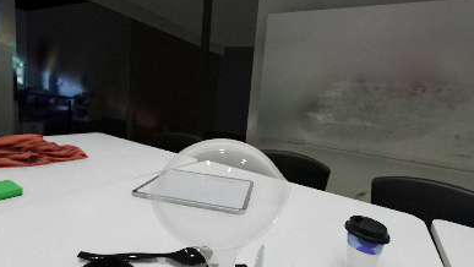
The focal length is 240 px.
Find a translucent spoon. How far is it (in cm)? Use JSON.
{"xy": [218, 222], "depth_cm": 8.6}
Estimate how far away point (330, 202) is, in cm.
85.0
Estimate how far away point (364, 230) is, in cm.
45.2
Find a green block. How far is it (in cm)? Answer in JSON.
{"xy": [1, 188], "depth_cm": 66.4}
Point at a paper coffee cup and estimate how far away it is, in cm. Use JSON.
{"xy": [357, 257], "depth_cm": 46.4}
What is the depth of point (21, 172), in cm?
83.9
